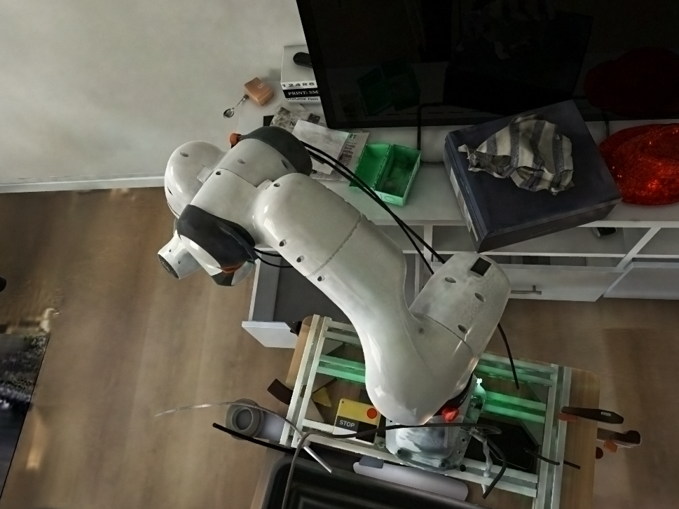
At what distance from the camera does the point at (x=676, y=470) appear? Say it as you would aloud.
one hundred fifty-eight centimetres

is the green storage box @ (x=382, y=162) behind the point at (x=103, y=204) depth-wise
Reply YES or NO.
NO

Where along the depth axis is the grey striped cloth @ (x=527, y=151), counting from the camera? Say it as you would aloud.
one hundred eleven centimetres

Give the depth of the small orange box @ (x=261, y=90) relative to the camera. Say it as you would aloud.
one hundred fifty-two centimetres

What is the distance between the camera and the dark box @ (x=560, y=223)? Say it as you would aloud.
one hundred twenty-two centimetres

whether the point at (x=677, y=197) is farther from the viewer than the point at (x=559, y=339)
Reply YES or NO.
NO

Next: the point at (x=282, y=36) or the point at (x=540, y=420), which is closer to the camera?
the point at (x=540, y=420)

How far off is the point at (x=314, y=22) from whoever took this picture? Say it as you would aloud.
one hundred twelve centimetres

